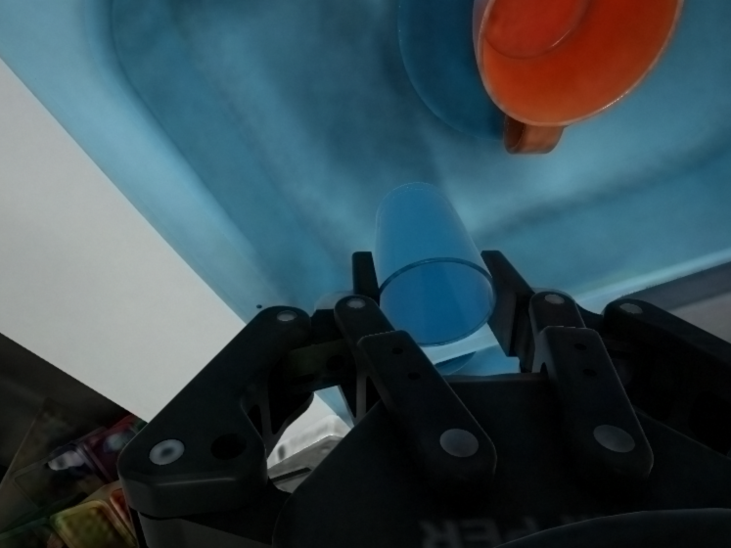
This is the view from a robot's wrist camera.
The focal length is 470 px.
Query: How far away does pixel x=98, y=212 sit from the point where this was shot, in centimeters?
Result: 27.1 centimeters
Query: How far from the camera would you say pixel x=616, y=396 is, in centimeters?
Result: 8.6 centimeters
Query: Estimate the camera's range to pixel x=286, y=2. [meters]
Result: 0.172 meters
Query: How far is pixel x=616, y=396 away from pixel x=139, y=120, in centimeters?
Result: 13.8 centimeters
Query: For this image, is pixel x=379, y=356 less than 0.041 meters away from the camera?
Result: no
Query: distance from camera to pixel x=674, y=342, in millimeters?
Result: 111 millimeters
